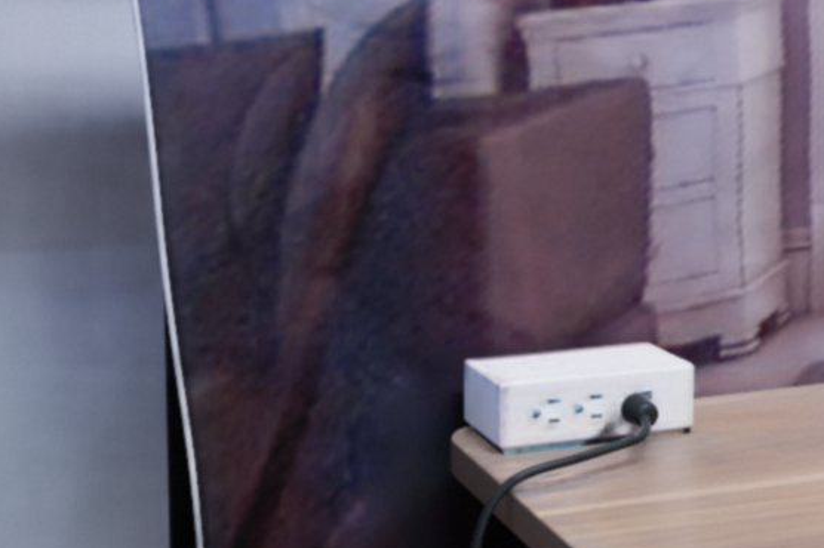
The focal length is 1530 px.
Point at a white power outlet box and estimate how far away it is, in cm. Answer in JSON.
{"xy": [512, 384], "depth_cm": 97.6}
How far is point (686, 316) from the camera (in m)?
1.100
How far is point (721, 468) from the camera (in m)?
0.961
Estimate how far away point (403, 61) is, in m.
0.991
